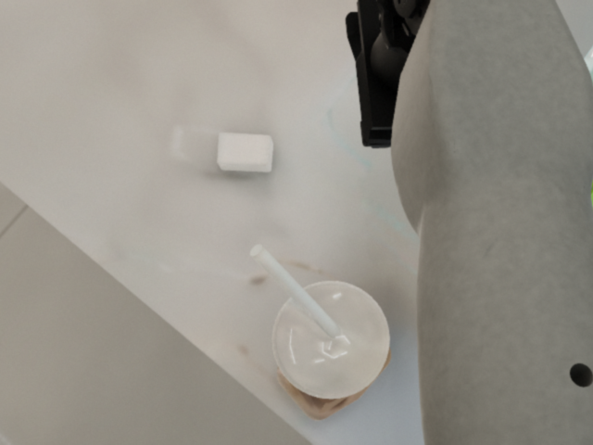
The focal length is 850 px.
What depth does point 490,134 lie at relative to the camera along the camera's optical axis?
42.0 centimetres

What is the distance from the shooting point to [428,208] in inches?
17.24

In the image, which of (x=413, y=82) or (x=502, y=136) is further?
(x=413, y=82)

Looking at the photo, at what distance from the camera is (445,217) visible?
0.42 m

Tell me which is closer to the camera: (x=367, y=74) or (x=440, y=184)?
(x=440, y=184)

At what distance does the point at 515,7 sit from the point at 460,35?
0.04 metres

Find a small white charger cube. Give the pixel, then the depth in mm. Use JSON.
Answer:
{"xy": [233, 149], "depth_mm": 861}

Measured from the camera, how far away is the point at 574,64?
0.45 m

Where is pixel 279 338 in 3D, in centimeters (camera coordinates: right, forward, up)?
(-1.4, 70.0, -9.5)

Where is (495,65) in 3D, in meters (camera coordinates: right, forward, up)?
(0.103, 0.438, 0.081)

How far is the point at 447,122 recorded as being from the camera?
0.42 metres

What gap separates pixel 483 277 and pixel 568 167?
3.17 inches

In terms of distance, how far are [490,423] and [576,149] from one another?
151mm

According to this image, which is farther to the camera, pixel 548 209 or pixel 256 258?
pixel 256 258

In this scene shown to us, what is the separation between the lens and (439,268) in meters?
0.41

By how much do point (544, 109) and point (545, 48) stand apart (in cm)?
4.0

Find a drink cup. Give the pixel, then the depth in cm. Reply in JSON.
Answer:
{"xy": [360, 354], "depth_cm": 69.1}

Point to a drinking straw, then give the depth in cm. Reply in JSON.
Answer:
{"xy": [321, 318], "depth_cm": 68.2}

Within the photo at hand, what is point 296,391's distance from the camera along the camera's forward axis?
2.569 feet

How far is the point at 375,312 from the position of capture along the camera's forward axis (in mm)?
698
